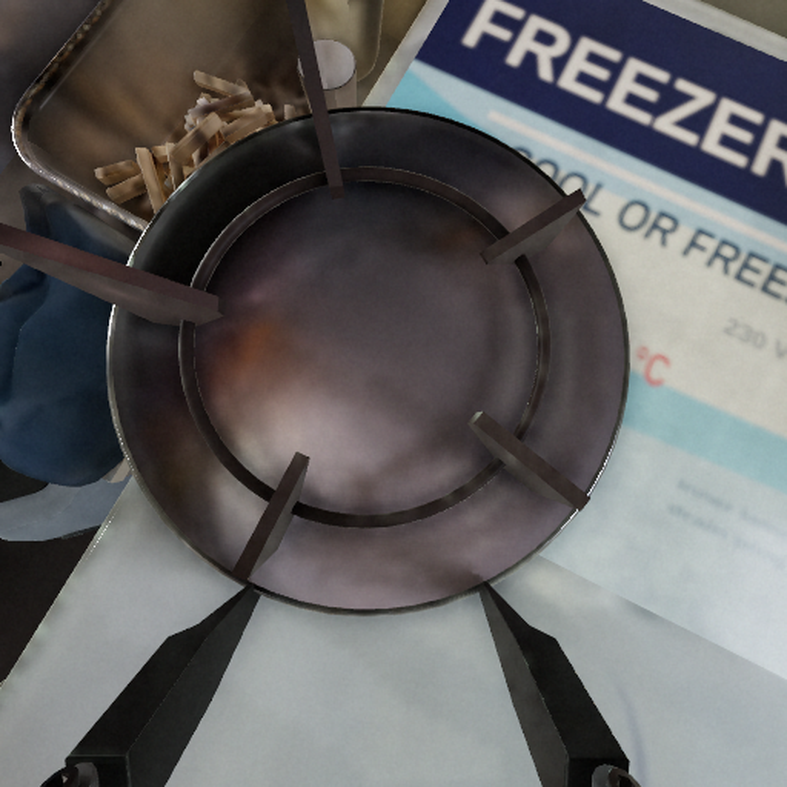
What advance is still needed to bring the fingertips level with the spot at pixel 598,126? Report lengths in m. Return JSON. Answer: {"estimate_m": 0.042}
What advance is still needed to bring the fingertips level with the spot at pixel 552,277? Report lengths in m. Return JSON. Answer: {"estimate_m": 0.015}
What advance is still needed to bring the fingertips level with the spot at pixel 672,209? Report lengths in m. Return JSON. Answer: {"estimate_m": 0.033}
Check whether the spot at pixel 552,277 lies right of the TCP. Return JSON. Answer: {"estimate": true}
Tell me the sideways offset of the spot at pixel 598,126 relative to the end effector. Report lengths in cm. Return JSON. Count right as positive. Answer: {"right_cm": 11.6}
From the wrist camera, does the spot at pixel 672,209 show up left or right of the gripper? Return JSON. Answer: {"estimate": "right"}
